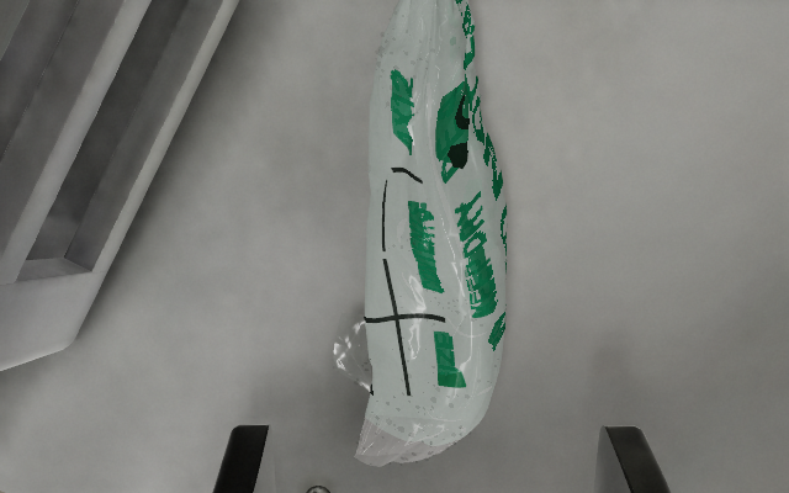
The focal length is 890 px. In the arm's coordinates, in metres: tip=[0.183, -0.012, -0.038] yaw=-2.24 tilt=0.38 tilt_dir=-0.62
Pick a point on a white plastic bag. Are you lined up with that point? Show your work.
White plastic bag: pixel (421, 337)
Spot straight below the gripper: (430, 410)
Error right in the picture ≈ -0.002 m
Error up in the picture ≈ 0.017 m
Picture right, in the arm's axes = (cos(yaw), sin(yaw)) = (cos(-2.24), sin(-2.24)) = (-0.620, -0.784)
Picture up, in the arm's axes = (-sin(yaw), cos(yaw)) = (0.784, -0.620)
Move = error right × picture right + error up × picture up = -0.002 × (-0.620, -0.784) + 0.017 × (0.784, -0.620) = (0.015, -0.009) m
Target = tip + move = (0.183, -0.012) + (0.015, -0.009) = (0.198, -0.021) m
Distance to move = √(0.015² + (-0.009)²) = 0.017 m
Lined up (within 0.02 m)? 0.017 < 0.02, so yes
